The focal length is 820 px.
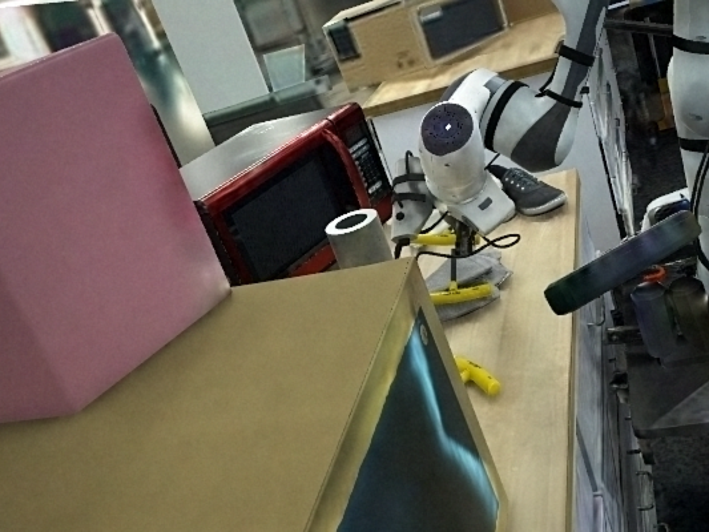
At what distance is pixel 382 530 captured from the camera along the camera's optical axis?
24.06 inches

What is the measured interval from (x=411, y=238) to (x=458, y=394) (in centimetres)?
39.2

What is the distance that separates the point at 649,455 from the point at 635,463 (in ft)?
1.07

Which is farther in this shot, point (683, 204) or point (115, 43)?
point (683, 204)

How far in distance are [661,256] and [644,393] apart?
1.762ft

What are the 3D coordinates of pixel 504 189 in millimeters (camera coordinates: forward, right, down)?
(1678, 307, -156)

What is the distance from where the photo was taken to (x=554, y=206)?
1581 millimetres

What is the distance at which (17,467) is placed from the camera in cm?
69.4

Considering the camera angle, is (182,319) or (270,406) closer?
(270,406)

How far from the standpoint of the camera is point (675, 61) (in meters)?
1.13

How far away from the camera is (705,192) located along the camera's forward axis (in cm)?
121.3

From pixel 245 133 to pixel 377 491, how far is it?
1.39m

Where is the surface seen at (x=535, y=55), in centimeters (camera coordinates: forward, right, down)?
(284.4, 62.8, -73.2)

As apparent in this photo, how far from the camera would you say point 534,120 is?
1.06 m

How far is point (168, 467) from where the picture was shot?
62.4 cm

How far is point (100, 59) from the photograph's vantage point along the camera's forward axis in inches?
30.40

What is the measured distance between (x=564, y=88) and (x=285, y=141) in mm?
730

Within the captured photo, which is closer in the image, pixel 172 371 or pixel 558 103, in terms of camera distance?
pixel 172 371

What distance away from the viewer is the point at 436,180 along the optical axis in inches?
43.44

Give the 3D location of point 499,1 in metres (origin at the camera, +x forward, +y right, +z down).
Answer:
(3.038, 0.537, -0.978)

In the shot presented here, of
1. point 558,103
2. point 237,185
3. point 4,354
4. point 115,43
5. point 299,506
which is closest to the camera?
point 299,506

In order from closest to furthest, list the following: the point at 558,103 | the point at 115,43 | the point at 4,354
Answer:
the point at 4,354 < the point at 115,43 < the point at 558,103

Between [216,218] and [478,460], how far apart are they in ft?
2.49
